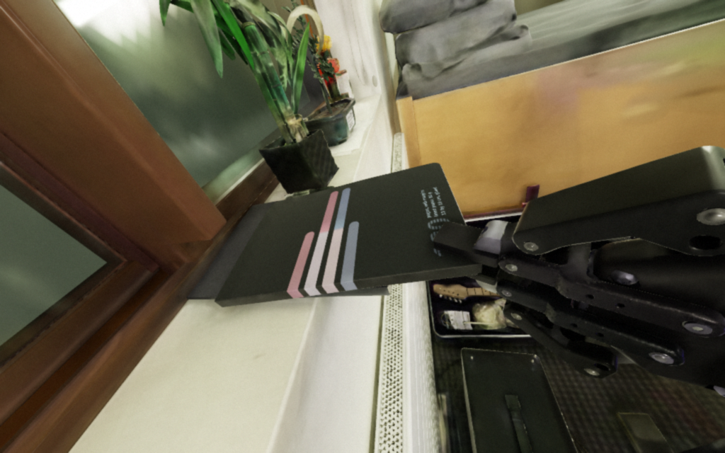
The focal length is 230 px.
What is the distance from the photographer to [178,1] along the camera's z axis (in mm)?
213

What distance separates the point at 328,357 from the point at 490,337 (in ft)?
3.623

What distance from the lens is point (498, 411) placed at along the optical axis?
58.2 cm

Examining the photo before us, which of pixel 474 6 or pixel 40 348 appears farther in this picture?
pixel 474 6

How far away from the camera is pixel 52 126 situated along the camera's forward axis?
160 millimetres

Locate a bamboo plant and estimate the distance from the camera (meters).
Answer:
[292, 166], 0.314 meters

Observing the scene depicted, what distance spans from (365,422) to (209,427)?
0.568ft

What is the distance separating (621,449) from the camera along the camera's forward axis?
0.762 m

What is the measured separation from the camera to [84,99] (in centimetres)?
14.6

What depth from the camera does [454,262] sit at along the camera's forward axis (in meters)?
0.141

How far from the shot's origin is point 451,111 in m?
0.922

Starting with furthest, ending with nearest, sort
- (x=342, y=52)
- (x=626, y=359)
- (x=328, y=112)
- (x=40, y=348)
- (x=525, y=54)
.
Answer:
(x=525, y=54)
(x=342, y=52)
(x=328, y=112)
(x=40, y=348)
(x=626, y=359)

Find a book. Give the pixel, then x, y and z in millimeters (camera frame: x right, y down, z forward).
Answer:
(390,216), at (23, -8, 192)

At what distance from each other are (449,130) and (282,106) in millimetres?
856

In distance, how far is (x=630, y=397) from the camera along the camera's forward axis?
84.5 cm

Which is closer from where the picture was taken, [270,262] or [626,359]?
[626,359]

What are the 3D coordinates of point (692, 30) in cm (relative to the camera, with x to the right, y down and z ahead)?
(98.6, -58.8, 70.0)

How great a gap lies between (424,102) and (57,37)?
959 millimetres

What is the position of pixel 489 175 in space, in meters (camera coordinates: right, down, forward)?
(0.582, -0.232, 1.071)

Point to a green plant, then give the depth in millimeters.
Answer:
(340, 127), 434 millimeters
